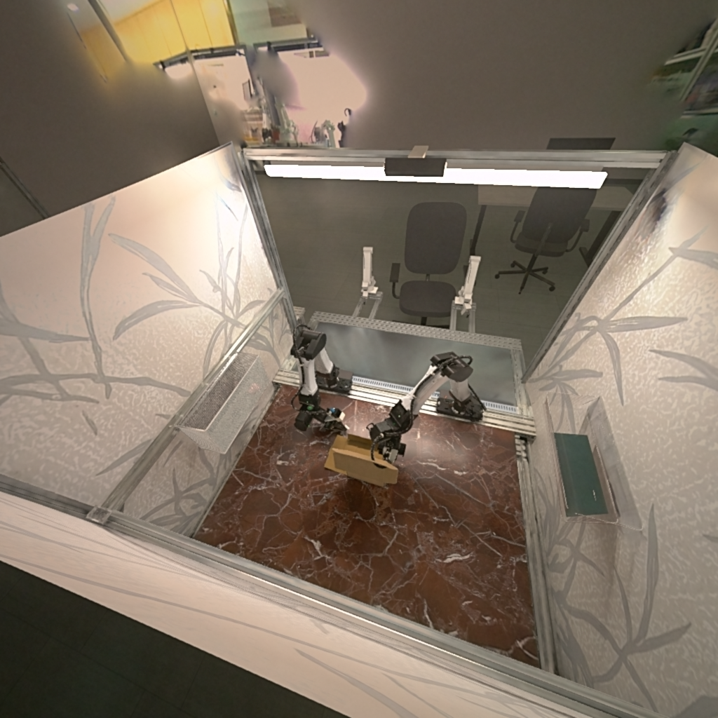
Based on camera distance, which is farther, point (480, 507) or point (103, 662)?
point (103, 662)

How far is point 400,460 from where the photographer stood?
1.11m

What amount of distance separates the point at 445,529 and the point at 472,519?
0.11 m

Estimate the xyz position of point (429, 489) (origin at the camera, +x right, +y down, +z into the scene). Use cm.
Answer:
(26.6, 49.1, 103.3)

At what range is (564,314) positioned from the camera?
1.03 meters

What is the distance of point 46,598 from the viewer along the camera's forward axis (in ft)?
4.81

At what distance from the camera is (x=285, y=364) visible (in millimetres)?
1505

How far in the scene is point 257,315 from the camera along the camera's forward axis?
1.19 m

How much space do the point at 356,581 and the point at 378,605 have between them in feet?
0.29

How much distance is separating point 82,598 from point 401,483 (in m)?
1.87

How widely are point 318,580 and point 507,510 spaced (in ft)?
2.24

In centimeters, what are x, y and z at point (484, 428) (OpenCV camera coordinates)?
(54.4, 30.0, 118.9)

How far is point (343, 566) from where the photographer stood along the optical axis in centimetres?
88.6

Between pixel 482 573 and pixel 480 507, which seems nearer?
pixel 482 573

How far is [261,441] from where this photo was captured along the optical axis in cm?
119.8

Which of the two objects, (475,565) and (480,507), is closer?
(475,565)

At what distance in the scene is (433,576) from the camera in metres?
0.86

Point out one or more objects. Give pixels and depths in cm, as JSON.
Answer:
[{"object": "clear plastic bin", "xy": [572, 421], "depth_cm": 85.3}, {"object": "white wire basket", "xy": [202, 435], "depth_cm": 86.7}]
